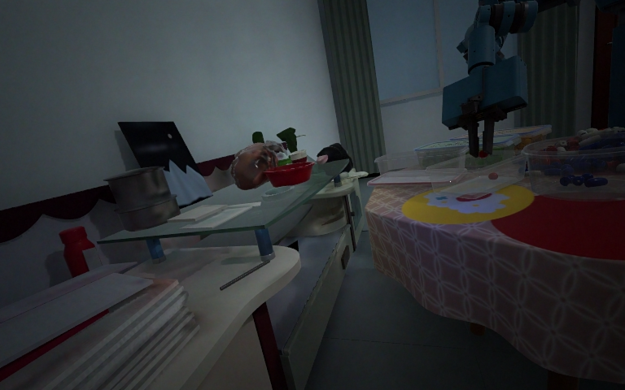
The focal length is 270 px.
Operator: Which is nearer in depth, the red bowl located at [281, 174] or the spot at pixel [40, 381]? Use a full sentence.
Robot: Between the red bowl located at [281, 174] and the spot at pixel [40, 381], the one closer to the camera is the spot at pixel [40, 381].
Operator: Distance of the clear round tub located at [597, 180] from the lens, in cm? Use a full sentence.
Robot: The camera sees the clear round tub located at [597, 180] at a depth of 36 cm.
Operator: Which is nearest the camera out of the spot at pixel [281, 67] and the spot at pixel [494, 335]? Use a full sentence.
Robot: When the spot at pixel [281, 67] and the spot at pixel [494, 335] are compared by distance to the camera, the closer is the spot at pixel [494, 335].
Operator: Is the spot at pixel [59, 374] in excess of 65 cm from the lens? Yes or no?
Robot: no
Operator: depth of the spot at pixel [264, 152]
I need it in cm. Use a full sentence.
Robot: Along the camera's viewing axis, the spot at pixel [264, 152] is 94 cm out.
